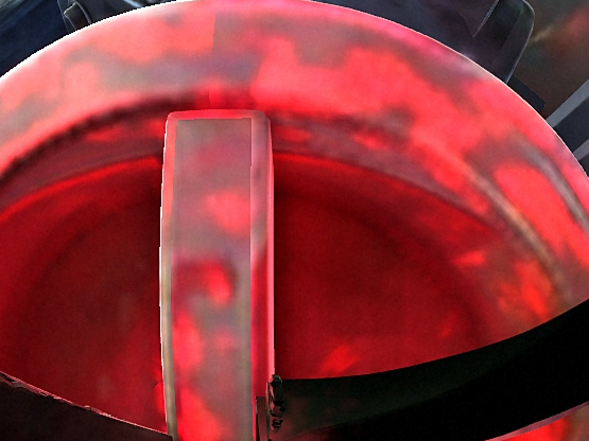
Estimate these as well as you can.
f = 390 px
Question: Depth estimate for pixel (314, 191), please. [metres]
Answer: The depth is 0.076 m.

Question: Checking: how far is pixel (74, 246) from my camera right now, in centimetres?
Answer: That's 7.5 cm.

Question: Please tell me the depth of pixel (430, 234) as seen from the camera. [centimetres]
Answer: Depth: 7.2 cm.

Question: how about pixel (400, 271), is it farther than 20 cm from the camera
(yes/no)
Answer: No

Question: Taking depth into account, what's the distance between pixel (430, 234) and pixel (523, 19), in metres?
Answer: About 0.288 m, straight-line.

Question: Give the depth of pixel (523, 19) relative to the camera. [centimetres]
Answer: That's 24.7 cm.

